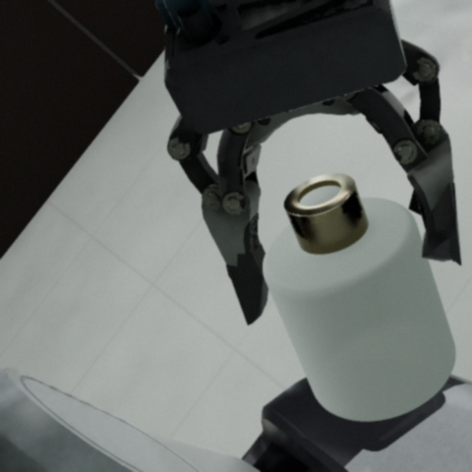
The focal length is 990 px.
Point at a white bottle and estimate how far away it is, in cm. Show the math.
Position in the image: (358, 371)
Endpoints: (290, 339), (436, 286)
Apparent span = √((436 − 290)² + (339 − 286)²) = 155 px
Actual span ≈ 6.3 cm
Distance = focal length × actual span / apparent span = 990 × 6.3 / 155 = 40.2 cm
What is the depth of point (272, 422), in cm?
110.7
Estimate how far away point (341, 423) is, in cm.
102.2
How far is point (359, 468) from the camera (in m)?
0.960
